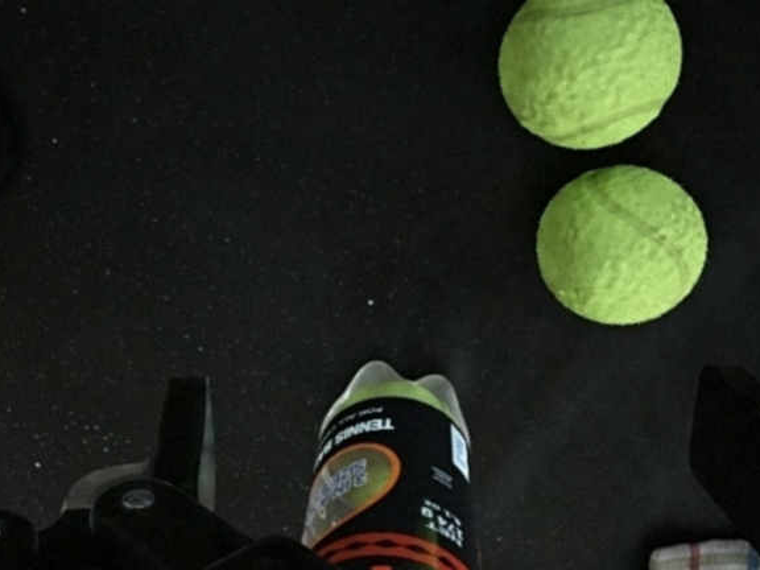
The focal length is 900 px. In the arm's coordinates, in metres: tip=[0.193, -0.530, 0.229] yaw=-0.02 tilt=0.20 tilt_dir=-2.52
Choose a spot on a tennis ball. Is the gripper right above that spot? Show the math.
Tennis ball: at (635, 250)
Going straight down, the gripper lands at: (430, 81)
Error right in the image ~ 0.083 m
Error up in the image ~ -0.050 m
Image right, in the arm's axes = (cos(yaw), sin(yaw)) = (cos(-0.02), sin(-0.02)) = (1.000, -0.020)
Image up, in the arm's axes = (-sin(yaw), cos(yaw)) = (0.020, 1.000)
Move = error right * image right + error up * image up = 0.083 * (1.000, -0.020) + (-0.050) * (0.020, 1.000) = (0.082, -0.052) m
Goal = tip + move = (0.193, -0.530) + (0.082, -0.052) = (0.275, -0.582) m
Length of the move = sqrt(0.082**2 + (-0.052)**2) = 0.097 m
Lined up (within 0.02 m)? 0.097 >= 0.02, so no
